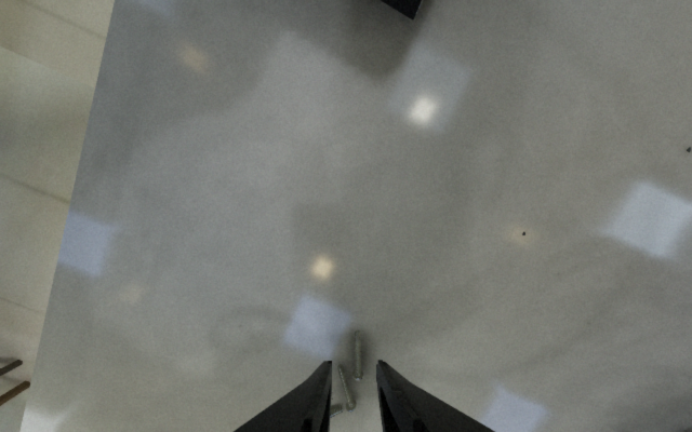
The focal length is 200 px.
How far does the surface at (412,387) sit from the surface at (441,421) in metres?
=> 0.025m
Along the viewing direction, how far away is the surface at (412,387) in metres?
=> 0.086m
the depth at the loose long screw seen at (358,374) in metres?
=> 0.139m
